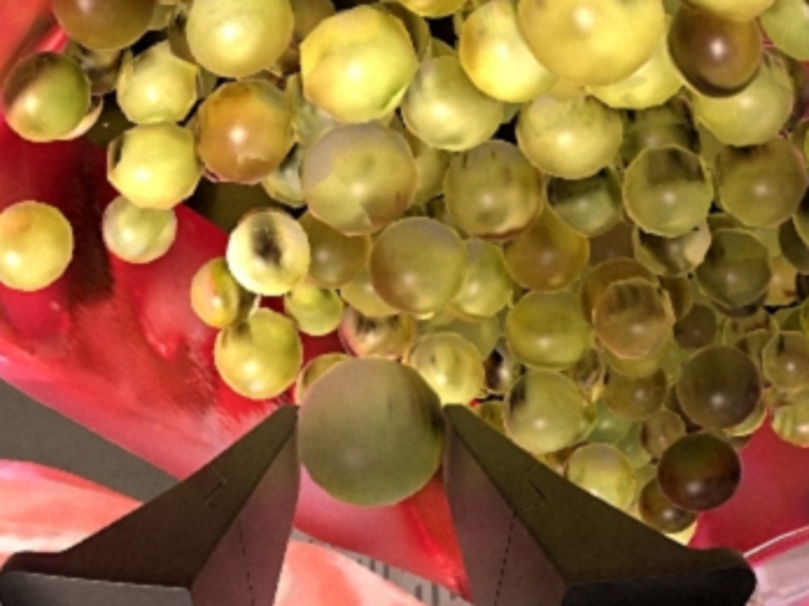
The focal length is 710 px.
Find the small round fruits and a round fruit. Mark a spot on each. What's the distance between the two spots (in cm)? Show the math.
Small round fruits: at (588, 131), depth: about 19.6 cm
Round fruit: at (360, 446), depth: about 13.0 cm
Difference across the image: about 10.1 cm
Depth difference = 19.6 - 13.0 = 6.6 cm
Straight-line distance = sqrt(difference across the image^2 + depth difference^2) = sqrt(10.1^2 + 6.6^2) = 12.1 cm
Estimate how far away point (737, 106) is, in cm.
16.8
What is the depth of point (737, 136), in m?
0.17
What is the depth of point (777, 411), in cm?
29.4
